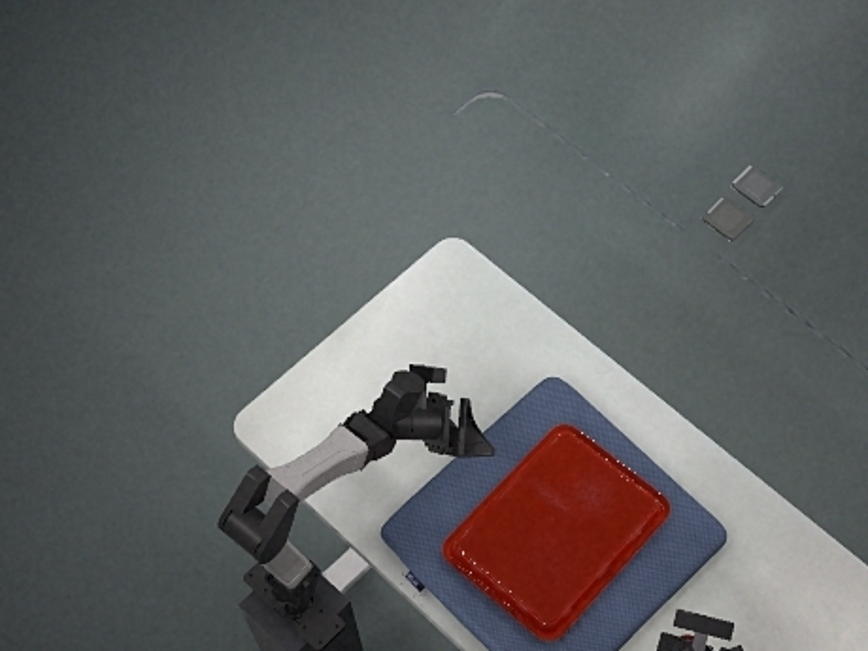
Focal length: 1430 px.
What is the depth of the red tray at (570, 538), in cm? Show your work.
True size ≈ 34.1 cm
Edges: (493, 599), (617, 460)
Apparent size = √((617 - 493)² + (599 - 460)²) = 186 px
Depth = focal length × true size / apparent size = 1430 × 34.1 / 186 = 262.2 cm
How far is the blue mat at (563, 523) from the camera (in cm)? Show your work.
True size ≈ 45.6 cm
Edges: (462, 625), (639, 448)
Apparent size = √((639 - 462)² + (625 - 448)²) = 250 px
Depth = focal length × true size / apparent size = 1430 × 45.6 / 250 = 260.8 cm
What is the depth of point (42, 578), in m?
3.28
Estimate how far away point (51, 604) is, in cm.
324.9
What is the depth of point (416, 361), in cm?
270.2
